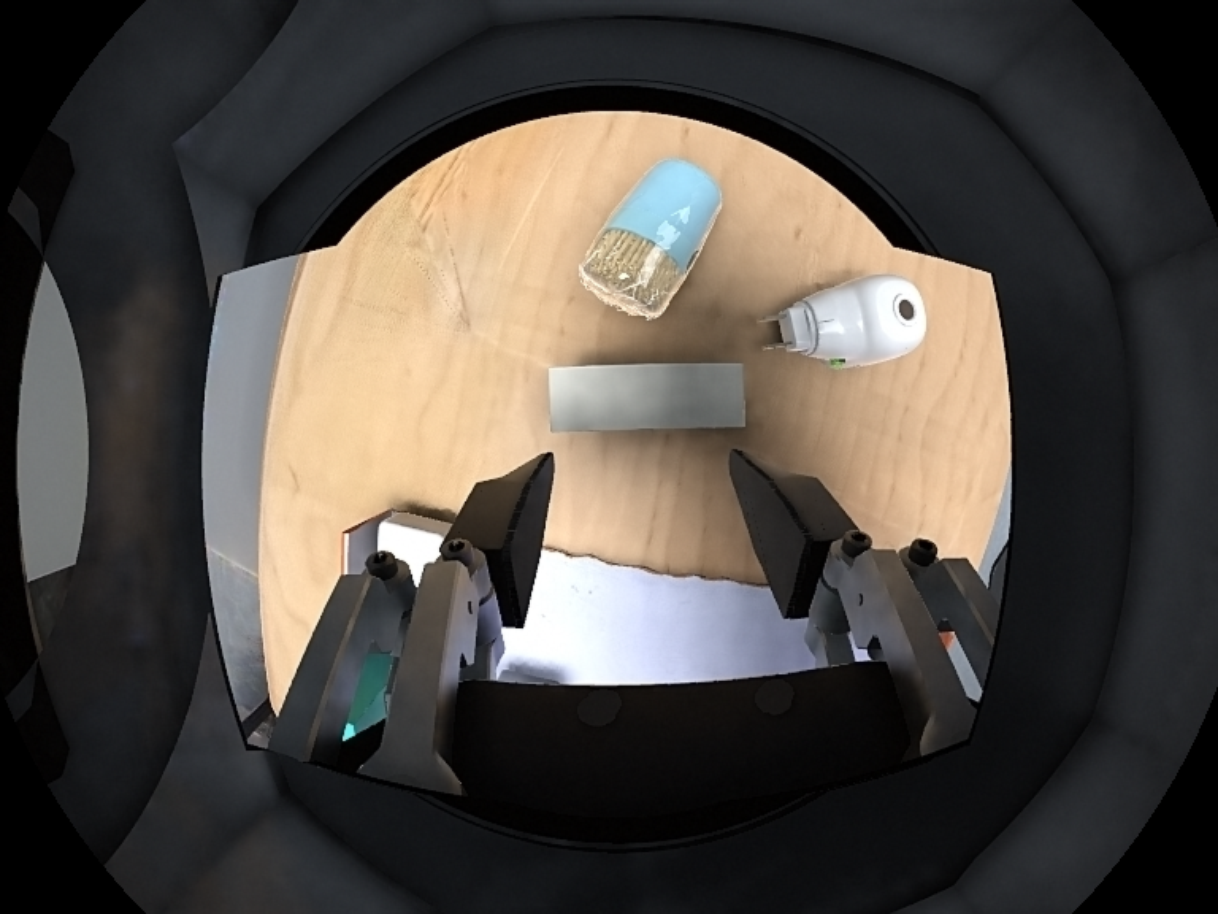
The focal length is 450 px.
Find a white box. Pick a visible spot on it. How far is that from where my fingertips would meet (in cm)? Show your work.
Where the fingertips would meet: at (642, 458), depth ≈ 13.5 cm
White box: at (627, 387), depth ≈ 15.8 cm
Forward = object depth - fingertip depth = 15.8 - 13.5 = 2.3 cm
Right of the fingertips ≈ -0.4 cm
Down from the fingertips ≈ -2.5 cm
Straight-line distance = sqrt(forward^2 + right^2 + down^2) = sqrt(2.3^2 + (-0.4)^2 + (-2.5)^2) = 3.4 cm
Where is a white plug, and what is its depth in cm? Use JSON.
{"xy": [860, 310], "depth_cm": 15.8}
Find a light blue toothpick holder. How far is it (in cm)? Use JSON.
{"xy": [698, 211], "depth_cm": 16.6}
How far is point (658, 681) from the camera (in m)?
0.226
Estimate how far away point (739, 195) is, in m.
0.199
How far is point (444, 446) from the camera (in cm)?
21.6
